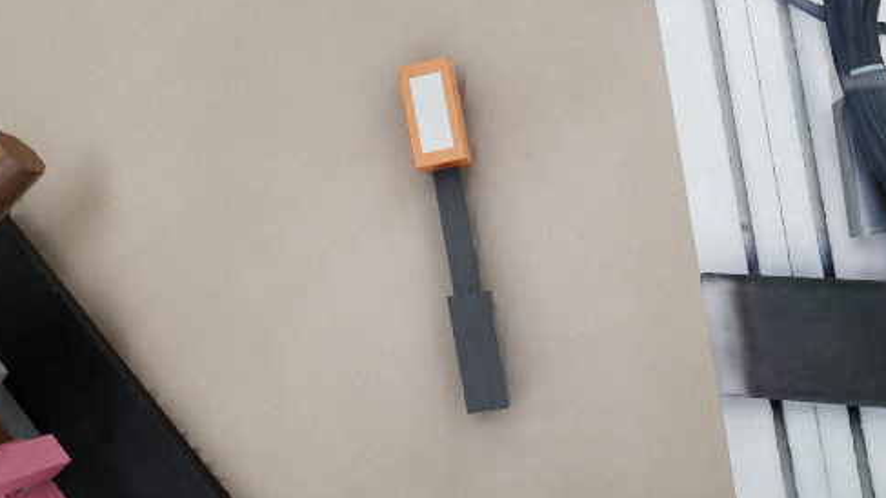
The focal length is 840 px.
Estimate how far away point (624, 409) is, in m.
0.24
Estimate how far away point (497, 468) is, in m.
0.25
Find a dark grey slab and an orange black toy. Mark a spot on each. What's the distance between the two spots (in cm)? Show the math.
Dark grey slab: at (875, 209), depth ≈ 34.6 cm
Orange black toy: at (483, 369), depth ≈ 23.8 cm
Difference across the image ≈ 18.3 cm
Depth difference = 34.6 - 23.8 = 10.8 cm
Straight-line distance = √(difference across the image² + depth difference²) = √(18.3² + 10.8²) = 21.2 cm
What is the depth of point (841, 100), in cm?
35.4
